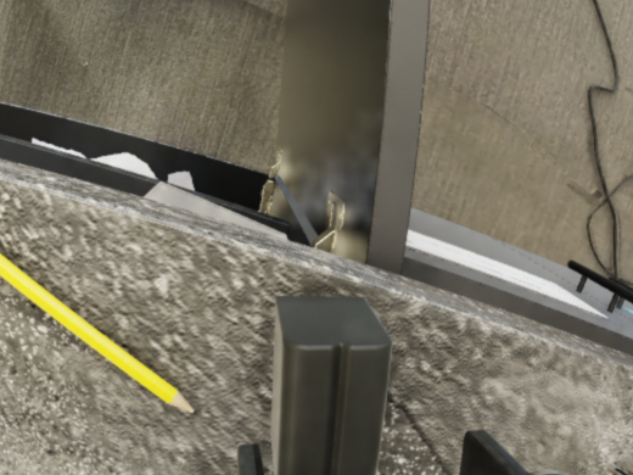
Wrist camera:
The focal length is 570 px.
The yellow pencil at (34, 295) appears at a camera distance of 22 cm.
Of the dark grey block at (320, 362) and pixel (479, 299), the lower depth value goes to the dark grey block at (320, 362).
distance from the yellow pencil at (34, 295) to pixel (88, 450) is roughly 8 cm
The estimated distance from pixel (592, 229) to the dark grey block at (320, 362) is 119 cm.
Pixel (479, 299) lies at a distance from pixel (426, 374) of about 21 cm.
The estimated depth of pixel (88, 450) from the camera is 25 cm.
In camera coordinates, pixel (592, 229) has a depth of 120 cm.
